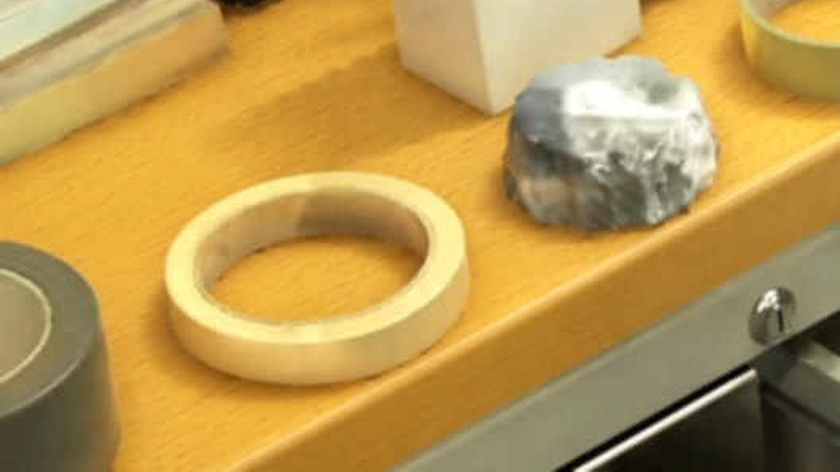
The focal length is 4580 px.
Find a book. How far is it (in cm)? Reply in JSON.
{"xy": [42, 124], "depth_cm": 165.7}
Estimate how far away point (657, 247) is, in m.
1.576
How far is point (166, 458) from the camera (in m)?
1.493
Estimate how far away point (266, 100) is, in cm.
167.5
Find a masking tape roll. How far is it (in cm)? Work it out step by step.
Pixel: (213, 240)
Edges: (168, 300), (465, 257)
Span in pixels = √((465 − 168)² + (300 − 257)²) = 300 px
True span ≈ 10.1 cm
Distance = focal length × true span ÷ span in pixels = 4580 × 10.1 ÷ 300 = 154.2 cm
